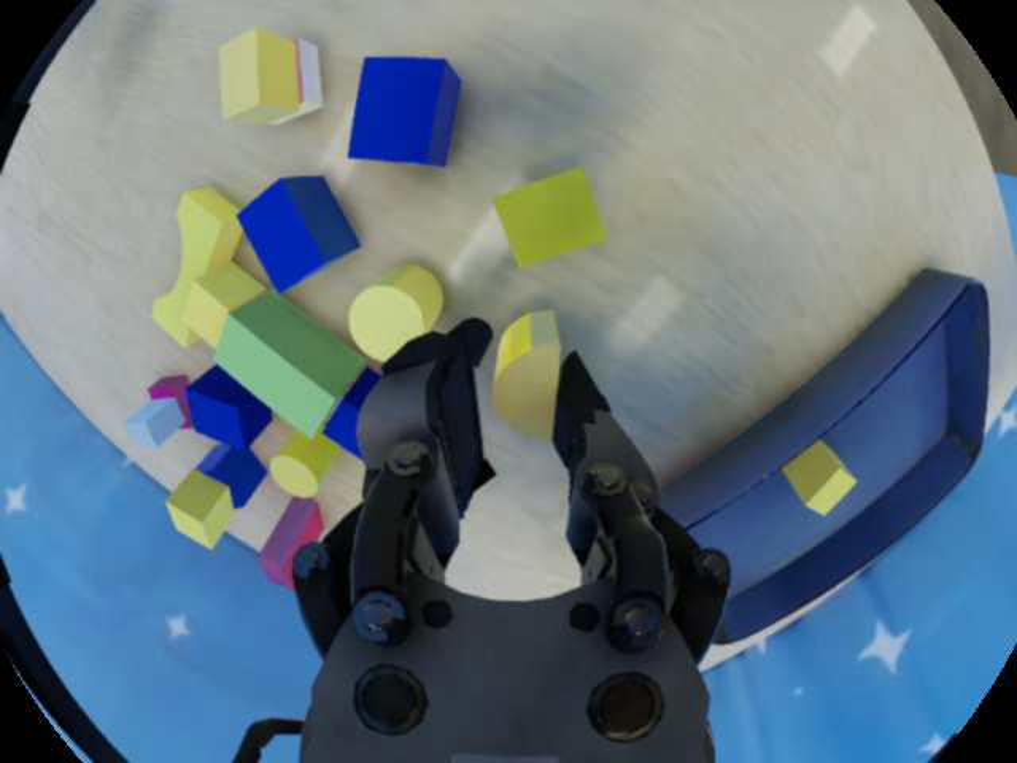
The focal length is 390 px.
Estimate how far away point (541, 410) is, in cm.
12.2
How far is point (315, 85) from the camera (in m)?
0.111
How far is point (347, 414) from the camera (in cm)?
15.3
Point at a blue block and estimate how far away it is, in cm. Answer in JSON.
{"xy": [229, 464], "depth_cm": 18.9}
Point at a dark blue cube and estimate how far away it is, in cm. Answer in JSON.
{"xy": [394, 102], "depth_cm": 9.7}
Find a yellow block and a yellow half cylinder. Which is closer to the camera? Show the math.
Yellow block: pixel (259, 59), depth ≈ 7.8 cm
Yellow half cylinder: pixel (518, 406), depth ≈ 12.2 cm
Depths: 7.8 < 12.2
Closer: yellow block
